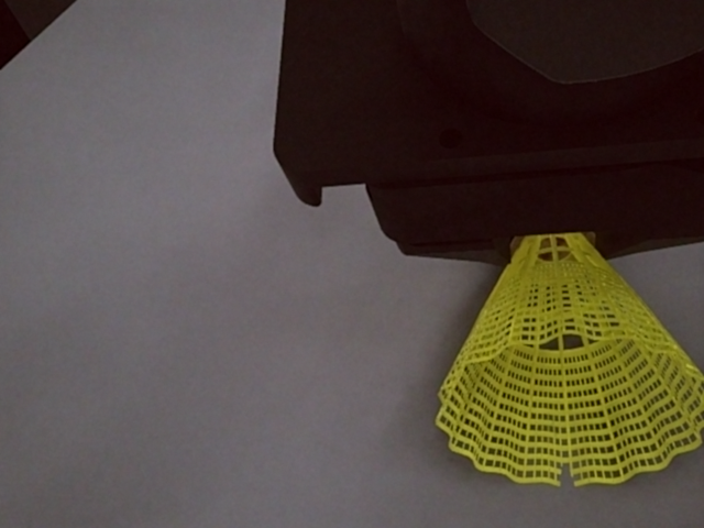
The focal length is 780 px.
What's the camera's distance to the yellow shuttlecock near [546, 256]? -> 22 cm.
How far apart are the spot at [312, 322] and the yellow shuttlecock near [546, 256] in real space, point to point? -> 7 cm.
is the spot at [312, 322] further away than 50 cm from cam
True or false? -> False.
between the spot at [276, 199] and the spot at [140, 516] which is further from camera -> The spot at [276, 199].
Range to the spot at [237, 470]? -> 21 cm.
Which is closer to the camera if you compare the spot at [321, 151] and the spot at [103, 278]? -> The spot at [321, 151].
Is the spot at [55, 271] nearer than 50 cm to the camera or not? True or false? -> True.
